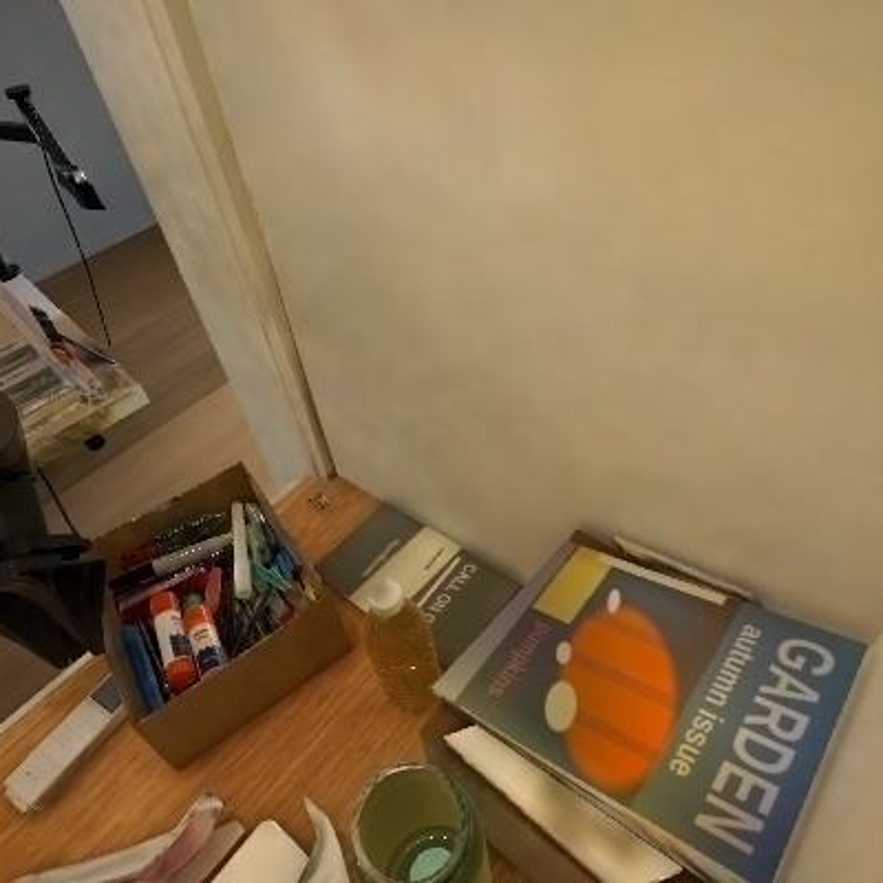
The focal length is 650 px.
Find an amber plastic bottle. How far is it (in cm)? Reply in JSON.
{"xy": [400, 683], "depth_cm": 58.0}
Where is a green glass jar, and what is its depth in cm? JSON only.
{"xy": [411, 800], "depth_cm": 50.9}
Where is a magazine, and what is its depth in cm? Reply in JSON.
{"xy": [687, 696], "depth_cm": 43.3}
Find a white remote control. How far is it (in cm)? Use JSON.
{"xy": [51, 760], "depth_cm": 62.1}
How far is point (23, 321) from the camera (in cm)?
118.1
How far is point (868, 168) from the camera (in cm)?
28.1
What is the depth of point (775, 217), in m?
0.32
